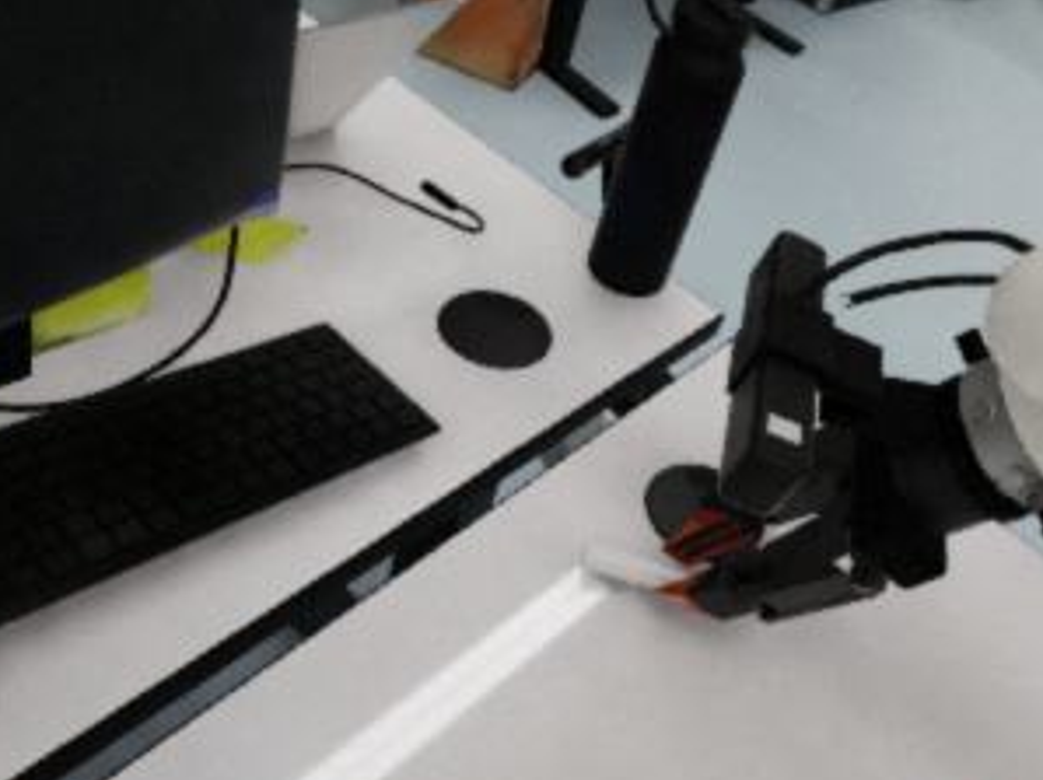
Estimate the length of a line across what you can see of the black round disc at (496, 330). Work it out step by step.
Real size ≈ 9.1 cm
Opposite edges: (437, 330), (553, 330)
Size in the image = 553 - 437 = 116 px
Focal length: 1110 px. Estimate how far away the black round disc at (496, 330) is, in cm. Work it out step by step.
Depth = focal length · real size / size in the image = 1110 · 9.1 / 116 = 87.1 cm
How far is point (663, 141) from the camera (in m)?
0.85
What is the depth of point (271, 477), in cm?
66.7
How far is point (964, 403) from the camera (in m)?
0.56
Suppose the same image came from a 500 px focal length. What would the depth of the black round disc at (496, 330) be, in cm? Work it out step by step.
Depth = focal length · real size / size in the image = 500 · 9.1 / 116 = 39.2 cm
